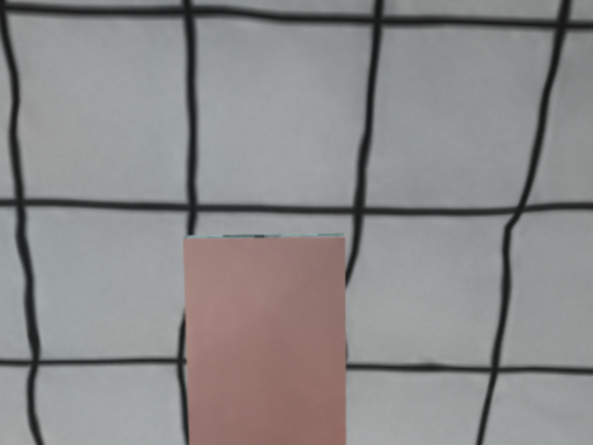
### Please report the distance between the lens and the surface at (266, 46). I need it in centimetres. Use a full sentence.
From where the picture was taken, the surface at (266, 46) is about 25.4cm away.

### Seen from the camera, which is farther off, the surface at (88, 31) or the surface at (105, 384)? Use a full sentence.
Checking the surface at (88, 31) against the surface at (105, 384), the farther from the camera turns out to be the surface at (105, 384).

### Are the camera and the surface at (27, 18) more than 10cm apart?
Yes.

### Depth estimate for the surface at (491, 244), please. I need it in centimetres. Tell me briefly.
The depth of the surface at (491, 244) is 28.4cm.

